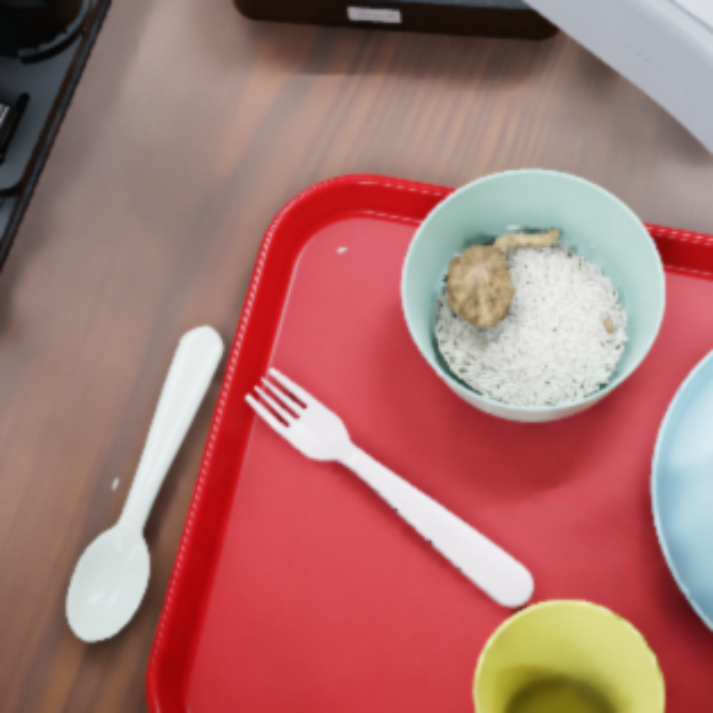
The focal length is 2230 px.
(1) Looking at the brown food waste at pixel <473, 280>, how wide is it? No need to be exact.
Solution: 3 cm
(2) depth from camera for the brown food waste at pixel <473, 280>
No need to be exact.
Solution: 103 cm
(3) Determine the distance from the white fork at pixel <312, 425> to the brown food waste at pixel <473, 280>. No need to be exact.
Solution: 10 cm
